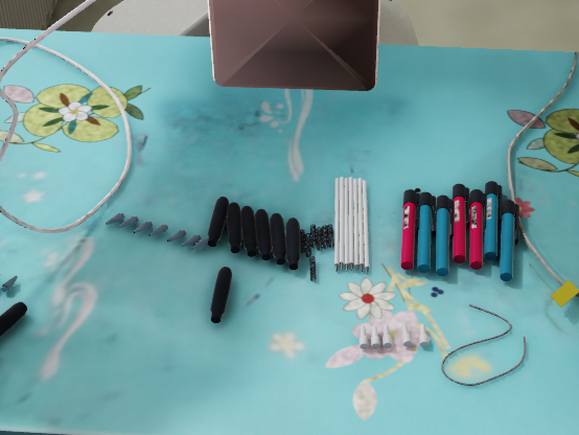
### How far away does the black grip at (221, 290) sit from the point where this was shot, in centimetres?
86.5

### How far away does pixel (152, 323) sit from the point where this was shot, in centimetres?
85.7

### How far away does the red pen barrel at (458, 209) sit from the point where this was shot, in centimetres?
93.1

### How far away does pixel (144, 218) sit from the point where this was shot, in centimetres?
94.0

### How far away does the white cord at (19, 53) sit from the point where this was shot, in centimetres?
79.8

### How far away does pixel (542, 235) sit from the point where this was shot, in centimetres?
92.5

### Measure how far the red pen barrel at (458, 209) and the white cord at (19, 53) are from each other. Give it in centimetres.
36.0

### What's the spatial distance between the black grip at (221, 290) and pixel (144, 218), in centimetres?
11.3

